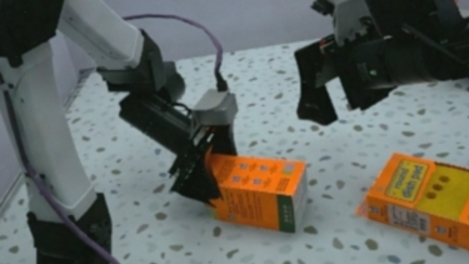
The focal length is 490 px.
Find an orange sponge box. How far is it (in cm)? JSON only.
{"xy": [284, 193], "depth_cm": 63.6}
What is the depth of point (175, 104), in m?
0.733
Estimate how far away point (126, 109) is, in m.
0.702
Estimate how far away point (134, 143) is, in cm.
96.0
